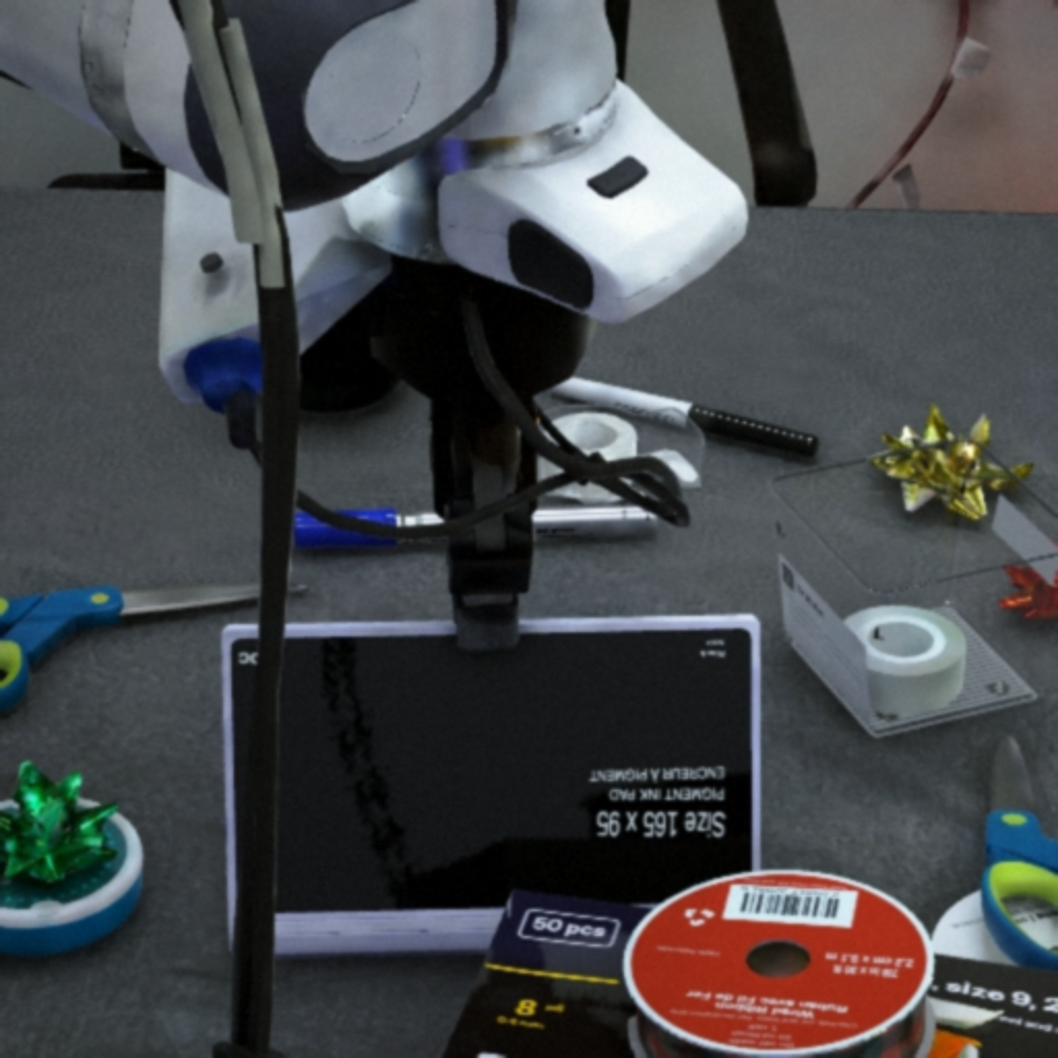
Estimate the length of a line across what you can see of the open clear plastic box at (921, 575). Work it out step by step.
Physical span ≈ 11.8 cm
Endpoints: (896, 450), (951, 719)
Apparent span = √((951 - 896)² + (719 - 450)²) = 275 px
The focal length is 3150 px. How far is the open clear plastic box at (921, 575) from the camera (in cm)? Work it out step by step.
Depth = focal length × physical span / apparent span = 3150 × 11.8 / 275 = 135.2 cm
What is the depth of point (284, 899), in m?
1.127
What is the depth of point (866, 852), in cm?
120.3
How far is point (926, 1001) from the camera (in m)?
1.027
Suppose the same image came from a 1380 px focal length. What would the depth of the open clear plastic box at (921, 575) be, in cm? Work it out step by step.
Depth = focal length × physical span / apparent span = 1380 × 11.8 / 275 = 59.2 cm
